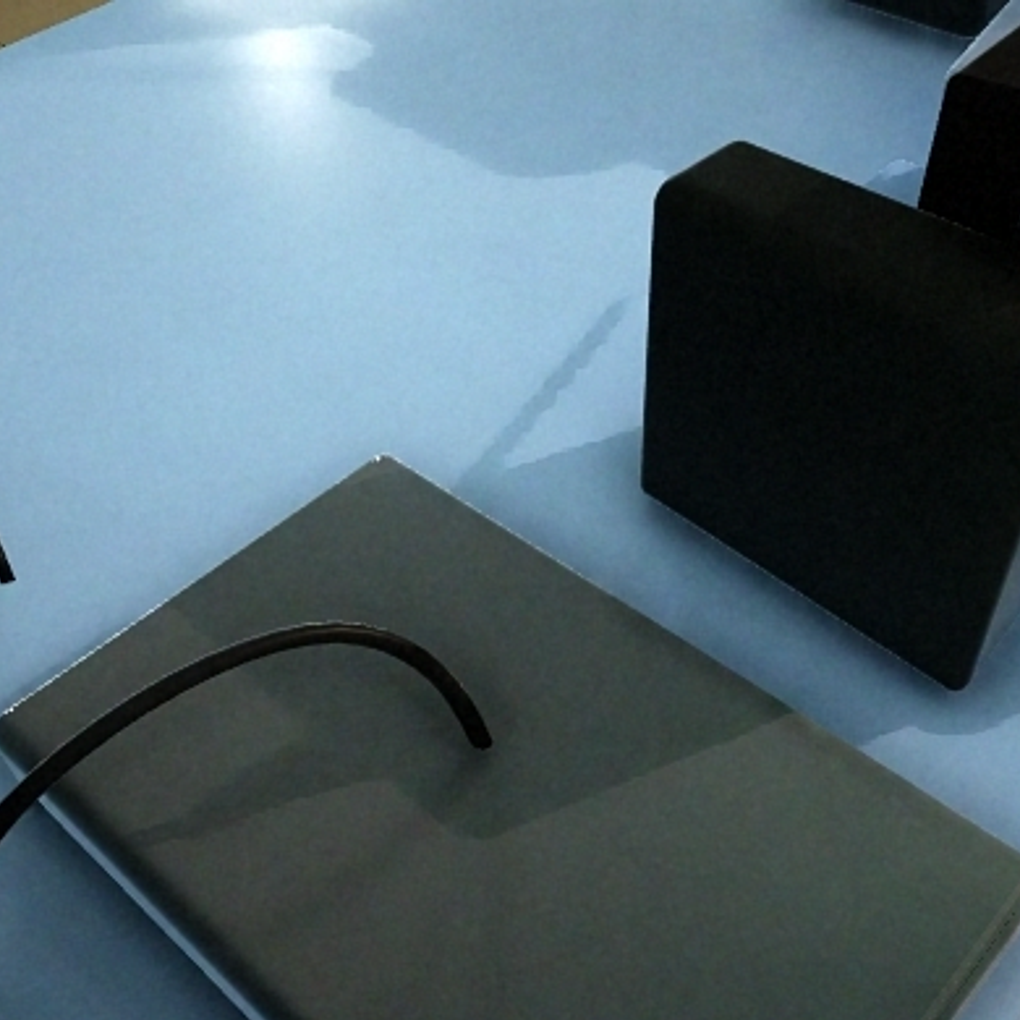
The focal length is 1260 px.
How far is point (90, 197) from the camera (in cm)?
41.5
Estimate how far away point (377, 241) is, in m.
0.390
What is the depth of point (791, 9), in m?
0.479
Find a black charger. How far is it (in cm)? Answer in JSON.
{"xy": [801, 357], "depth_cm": 24.4}
